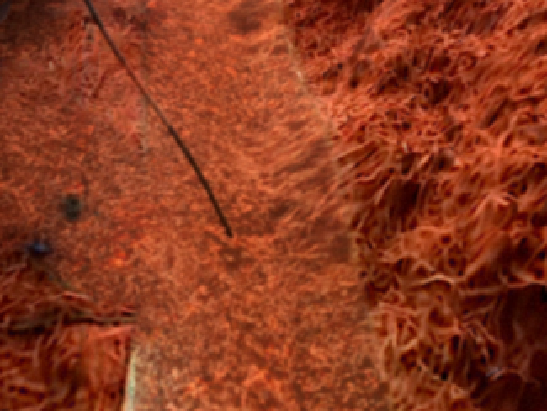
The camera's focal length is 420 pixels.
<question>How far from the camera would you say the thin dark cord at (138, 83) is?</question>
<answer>0.442 m</answer>
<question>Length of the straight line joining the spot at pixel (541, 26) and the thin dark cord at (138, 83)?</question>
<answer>0.460 m</answer>
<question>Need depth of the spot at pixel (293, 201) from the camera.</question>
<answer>0.557 m</answer>
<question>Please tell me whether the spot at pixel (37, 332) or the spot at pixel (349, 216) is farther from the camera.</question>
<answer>the spot at pixel (349, 216)</answer>
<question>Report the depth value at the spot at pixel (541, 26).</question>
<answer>0.483 m</answer>
